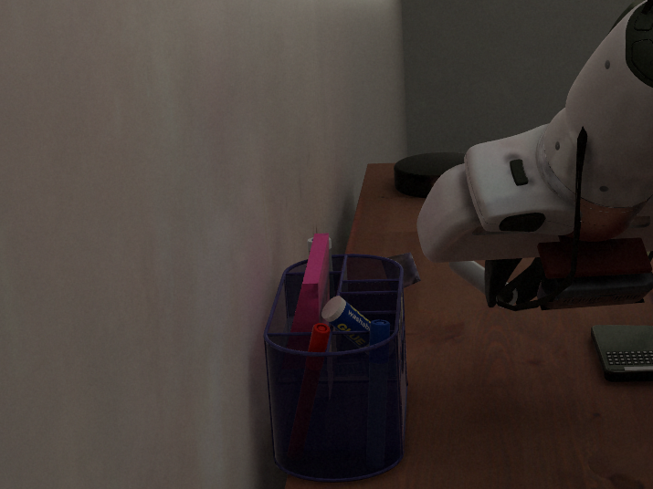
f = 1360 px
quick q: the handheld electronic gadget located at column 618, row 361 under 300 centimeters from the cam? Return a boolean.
true
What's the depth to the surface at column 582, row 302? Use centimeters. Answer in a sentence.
The surface at column 582, row 302 sits about 99.5 centimeters away.
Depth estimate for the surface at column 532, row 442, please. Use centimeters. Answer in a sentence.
Its depth is about 106.9 centimeters.
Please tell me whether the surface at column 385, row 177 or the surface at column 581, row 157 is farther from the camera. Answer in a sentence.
The surface at column 385, row 177 is further away.
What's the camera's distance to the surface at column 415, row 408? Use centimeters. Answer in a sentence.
It's about 114.0 centimeters away.
